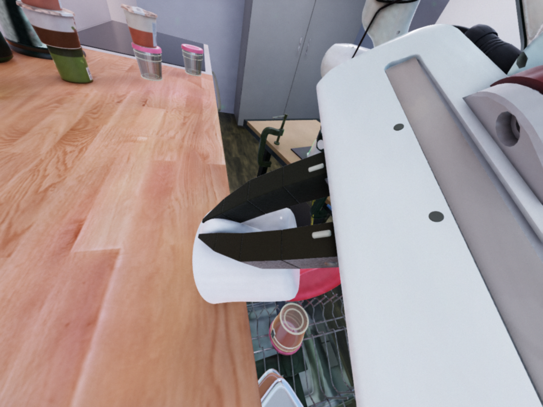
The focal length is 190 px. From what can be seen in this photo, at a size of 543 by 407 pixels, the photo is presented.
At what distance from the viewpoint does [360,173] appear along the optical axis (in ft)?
0.281

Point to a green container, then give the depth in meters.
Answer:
(63, 59), 0.474 meters

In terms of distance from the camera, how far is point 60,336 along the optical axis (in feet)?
0.579

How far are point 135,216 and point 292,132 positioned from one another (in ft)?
2.765

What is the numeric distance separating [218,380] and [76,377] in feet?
0.388

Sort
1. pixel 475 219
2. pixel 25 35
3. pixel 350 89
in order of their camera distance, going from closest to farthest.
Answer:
1. pixel 475 219
2. pixel 350 89
3. pixel 25 35

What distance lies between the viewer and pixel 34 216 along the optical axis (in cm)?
24.5

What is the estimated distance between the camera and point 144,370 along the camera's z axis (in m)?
0.174

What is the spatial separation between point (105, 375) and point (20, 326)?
0.306 ft

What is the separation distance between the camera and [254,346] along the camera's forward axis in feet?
2.386

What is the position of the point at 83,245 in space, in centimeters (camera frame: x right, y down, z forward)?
(-23.4, 5.2, 23.6)

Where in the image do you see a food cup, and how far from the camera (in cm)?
[65,29], 44.1 cm

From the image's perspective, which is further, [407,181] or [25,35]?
[25,35]

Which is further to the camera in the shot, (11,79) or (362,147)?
(11,79)

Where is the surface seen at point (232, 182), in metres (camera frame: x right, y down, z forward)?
(-0.366, -0.200, 1.771)

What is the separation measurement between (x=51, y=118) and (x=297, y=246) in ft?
1.919

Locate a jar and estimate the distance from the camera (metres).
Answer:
[284, 340], 0.406 metres

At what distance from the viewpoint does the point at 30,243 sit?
0.731 ft

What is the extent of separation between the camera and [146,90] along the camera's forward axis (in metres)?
0.588

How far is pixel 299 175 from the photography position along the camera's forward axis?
11.2cm
